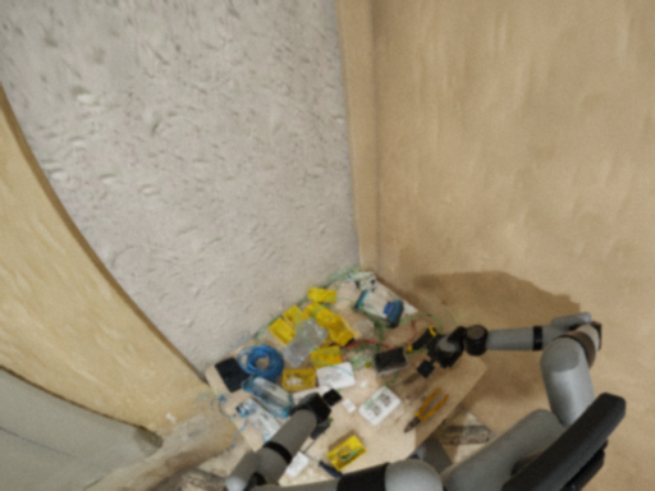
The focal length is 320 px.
Query: depth of pixel (509, 450)
Spell it out.
Result: thirty-one centimetres
Query: Not the pixel distance, the real one: how far is the white socket plate at (337, 380) from the yellow box at (317, 296)? Spell it out.
Result: thirty-four centimetres
Query: What's the distance to the yellow box at (317, 296) from the camera position? Spell it out.
Result: one hundred twenty-one centimetres
Query: Which one is more distant from the lens: pixel (279, 118) or the white socket plate at (337, 380)?
Result: the white socket plate at (337, 380)
Query: Which of the two, pixel (517, 316) or pixel (186, 428), is further from the camera?
Result: pixel (186, 428)
